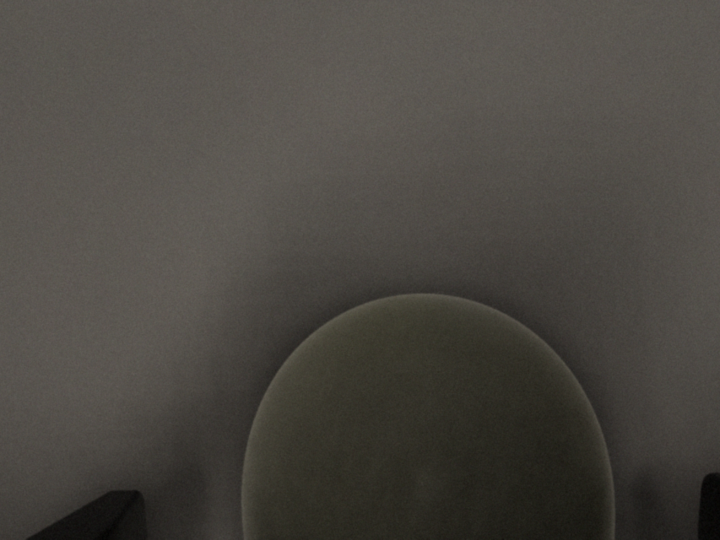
Input: What depth would a depth sensor at the camera report for pixel x=603, y=413 in centimetres?
Output: Somewhere near 13.5 centimetres.
Input: Work out how far pixel x=424, y=183 is from the camera's viewpoint. Report lengths in centimetres.
Output: The depth is 13.8 centimetres.
Input: Is pixel x=235, y=148 more remote from the camera than pixel x=353, y=460? True or false?
Output: true
Input: Find the distance between pixel x=280, y=492 and the camera. Report lengths in centimetres.
Output: Around 9.3 centimetres.
